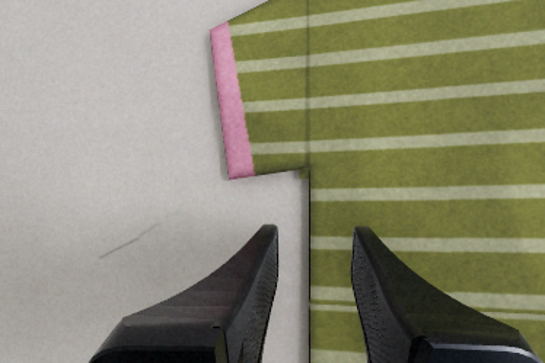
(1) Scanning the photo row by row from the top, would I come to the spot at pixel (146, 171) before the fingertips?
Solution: yes
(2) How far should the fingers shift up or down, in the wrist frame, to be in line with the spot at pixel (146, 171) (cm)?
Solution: up: 0.4
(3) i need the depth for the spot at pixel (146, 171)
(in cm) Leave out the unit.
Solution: 19.3
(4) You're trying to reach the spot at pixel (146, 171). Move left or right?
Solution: left
